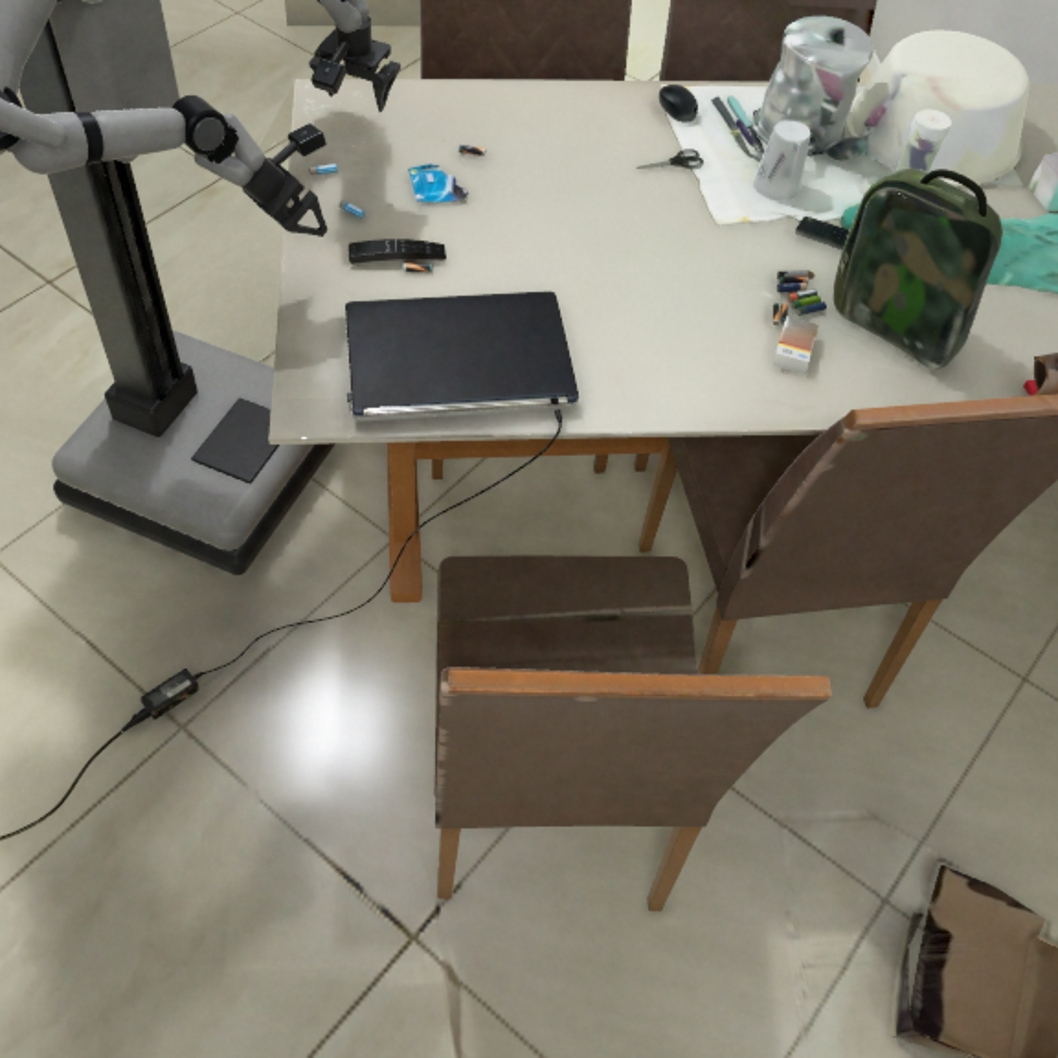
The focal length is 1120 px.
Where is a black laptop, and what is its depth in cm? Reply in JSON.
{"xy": [520, 359], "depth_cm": 172.3}
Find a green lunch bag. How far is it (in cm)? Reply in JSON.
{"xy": [921, 281], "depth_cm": 170.6}
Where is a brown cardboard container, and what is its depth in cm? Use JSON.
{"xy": [1035, 979], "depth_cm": 200.4}
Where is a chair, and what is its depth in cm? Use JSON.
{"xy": [779, 522], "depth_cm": 168.5}
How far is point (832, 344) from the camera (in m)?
1.812
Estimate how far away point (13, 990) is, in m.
1.945
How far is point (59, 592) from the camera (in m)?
2.420
